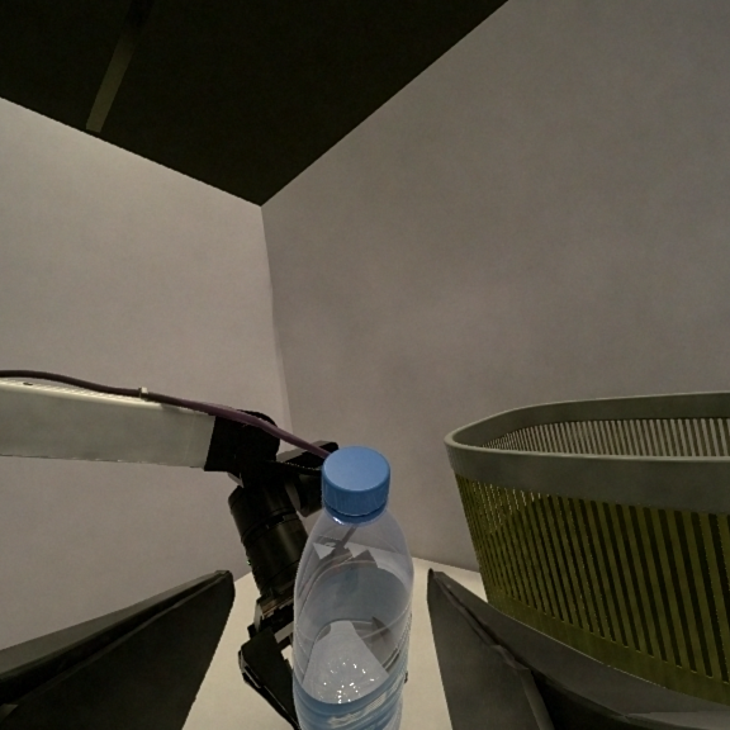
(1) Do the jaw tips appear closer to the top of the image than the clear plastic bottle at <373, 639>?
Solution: Yes.
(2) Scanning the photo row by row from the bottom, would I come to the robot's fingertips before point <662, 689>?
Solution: No.
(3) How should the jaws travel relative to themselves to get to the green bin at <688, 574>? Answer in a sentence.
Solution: Reaching the green bin at <688, 574> means the fingers travel 336 millimetres to the right, 217 millimetres down and 156 millimetres forward.
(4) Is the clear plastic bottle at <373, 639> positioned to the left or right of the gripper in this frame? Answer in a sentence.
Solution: To grasp the clear plastic bottle at <373, 639>, the jaws have to slide right.
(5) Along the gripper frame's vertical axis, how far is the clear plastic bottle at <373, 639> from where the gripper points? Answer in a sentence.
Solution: In the wrist view, the vertical jog that puts the tool tip in line with the clear plastic bottle at <373, 639> is 80 millimetres down.
